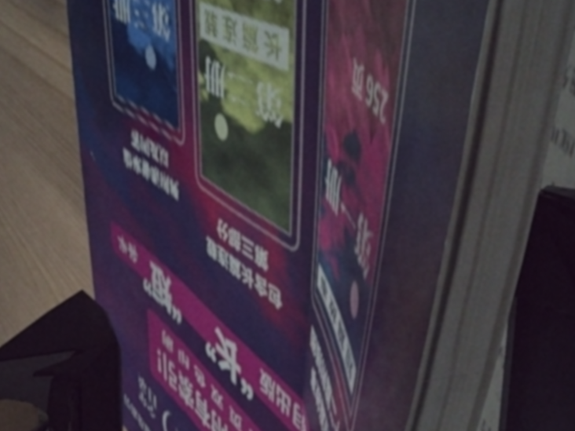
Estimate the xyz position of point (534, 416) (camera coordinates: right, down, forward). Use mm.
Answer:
(27, 22, 100)

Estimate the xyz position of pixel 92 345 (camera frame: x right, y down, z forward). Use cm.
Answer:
(-2.1, 1.4, 9.9)

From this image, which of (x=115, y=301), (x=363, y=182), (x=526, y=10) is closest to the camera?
(x=526, y=10)

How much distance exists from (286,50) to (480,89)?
0.08m

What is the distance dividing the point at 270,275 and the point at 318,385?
0.03m

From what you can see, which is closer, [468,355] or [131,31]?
[468,355]

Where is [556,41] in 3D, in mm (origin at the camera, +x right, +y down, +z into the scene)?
(21, -14, 71)

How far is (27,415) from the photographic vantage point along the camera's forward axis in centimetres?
6.8

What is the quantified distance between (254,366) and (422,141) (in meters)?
0.11

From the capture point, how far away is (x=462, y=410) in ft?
0.30

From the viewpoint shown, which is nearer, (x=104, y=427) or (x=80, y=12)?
(x=104, y=427)

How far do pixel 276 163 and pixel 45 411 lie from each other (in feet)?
0.27

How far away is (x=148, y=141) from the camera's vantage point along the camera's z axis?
0.21m

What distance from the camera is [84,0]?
0.22m

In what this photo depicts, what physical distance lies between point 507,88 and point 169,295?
166mm

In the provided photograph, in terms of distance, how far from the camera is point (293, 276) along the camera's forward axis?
165mm

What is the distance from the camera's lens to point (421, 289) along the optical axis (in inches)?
3.43

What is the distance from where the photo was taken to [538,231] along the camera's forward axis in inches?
3.76

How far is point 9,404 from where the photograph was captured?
7.0cm

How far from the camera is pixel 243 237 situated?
7.05 inches

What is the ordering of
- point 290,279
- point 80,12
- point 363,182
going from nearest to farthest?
point 363,182 < point 290,279 < point 80,12

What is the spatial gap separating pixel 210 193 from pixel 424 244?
0.11m

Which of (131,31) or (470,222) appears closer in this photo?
(470,222)
